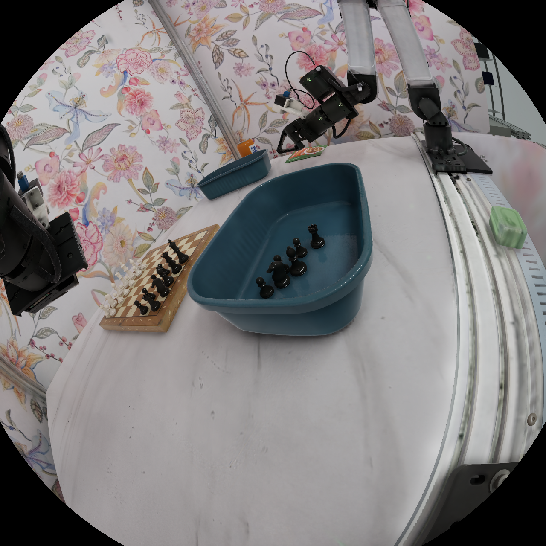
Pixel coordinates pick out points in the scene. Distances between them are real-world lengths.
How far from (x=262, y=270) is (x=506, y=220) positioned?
30.0 cm

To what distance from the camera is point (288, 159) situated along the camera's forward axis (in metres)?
0.633

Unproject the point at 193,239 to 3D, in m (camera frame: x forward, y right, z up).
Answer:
(0.402, -0.158, 0.066)

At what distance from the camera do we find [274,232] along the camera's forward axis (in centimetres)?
31.9

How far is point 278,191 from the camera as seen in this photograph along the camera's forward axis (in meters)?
0.320

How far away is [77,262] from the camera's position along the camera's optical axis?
136 millimetres

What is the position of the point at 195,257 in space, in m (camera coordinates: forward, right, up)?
(0.338, -0.129, 0.025)

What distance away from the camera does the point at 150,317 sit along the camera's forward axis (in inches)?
10.52

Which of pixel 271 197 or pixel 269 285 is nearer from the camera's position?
pixel 269 285

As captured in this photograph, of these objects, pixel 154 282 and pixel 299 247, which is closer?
pixel 299 247

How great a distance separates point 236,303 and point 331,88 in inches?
18.07

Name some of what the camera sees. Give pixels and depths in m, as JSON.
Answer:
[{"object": "green block", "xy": [503, 226], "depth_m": 0.123}]

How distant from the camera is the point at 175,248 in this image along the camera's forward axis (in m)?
0.329

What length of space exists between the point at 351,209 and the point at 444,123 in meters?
0.281

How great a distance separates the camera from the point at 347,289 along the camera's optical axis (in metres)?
0.118

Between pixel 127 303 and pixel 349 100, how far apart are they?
57.9 cm

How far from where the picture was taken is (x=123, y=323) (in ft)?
0.958

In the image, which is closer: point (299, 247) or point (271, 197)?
point (299, 247)
